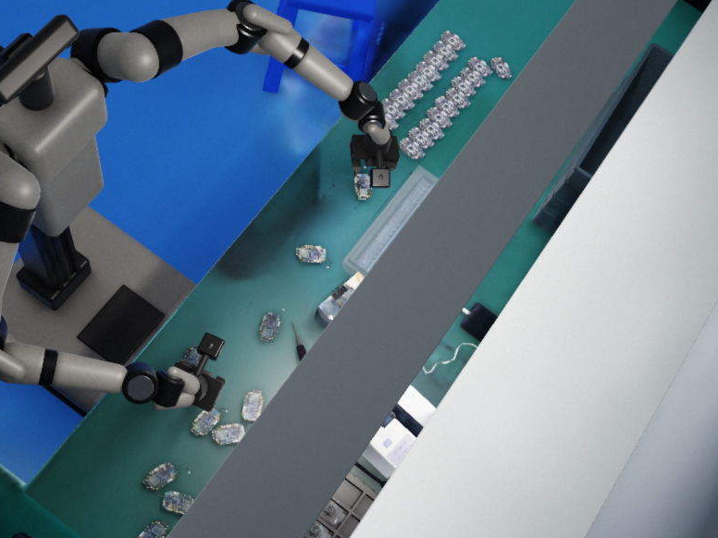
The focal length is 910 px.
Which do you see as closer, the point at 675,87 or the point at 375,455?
the point at 675,87

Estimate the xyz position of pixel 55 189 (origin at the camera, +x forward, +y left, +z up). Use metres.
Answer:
(1.704, 0.576, 0.150)

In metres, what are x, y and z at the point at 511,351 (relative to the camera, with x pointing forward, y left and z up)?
(1.469, -0.245, -0.133)

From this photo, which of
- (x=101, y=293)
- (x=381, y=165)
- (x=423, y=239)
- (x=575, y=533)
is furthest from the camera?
(x=101, y=293)

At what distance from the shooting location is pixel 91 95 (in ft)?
5.094

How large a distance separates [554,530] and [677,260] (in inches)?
20.79

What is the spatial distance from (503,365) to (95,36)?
0.897 metres

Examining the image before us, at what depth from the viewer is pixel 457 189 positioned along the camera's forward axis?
3.545 ft

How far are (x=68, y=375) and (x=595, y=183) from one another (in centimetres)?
97.9

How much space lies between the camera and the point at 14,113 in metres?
1.506

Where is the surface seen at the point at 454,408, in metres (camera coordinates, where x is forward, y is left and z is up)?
(1.416, -0.149, -0.217)

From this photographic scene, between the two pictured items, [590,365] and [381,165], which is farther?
[381,165]

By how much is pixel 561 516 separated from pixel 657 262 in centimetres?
47.9

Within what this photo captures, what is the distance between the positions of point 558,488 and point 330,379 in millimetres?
590

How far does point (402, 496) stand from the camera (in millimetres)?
1349

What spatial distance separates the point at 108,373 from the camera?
157.2 centimetres

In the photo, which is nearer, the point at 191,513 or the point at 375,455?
the point at 191,513

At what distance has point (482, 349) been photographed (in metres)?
1.461

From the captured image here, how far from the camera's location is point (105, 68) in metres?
1.580

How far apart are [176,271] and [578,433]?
1.470 metres

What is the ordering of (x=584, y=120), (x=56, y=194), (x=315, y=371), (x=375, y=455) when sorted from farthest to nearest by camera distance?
(x=375, y=455)
(x=56, y=194)
(x=584, y=120)
(x=315, y=371)

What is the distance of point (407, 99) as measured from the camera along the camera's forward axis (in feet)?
7.424

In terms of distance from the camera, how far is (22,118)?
1505mm
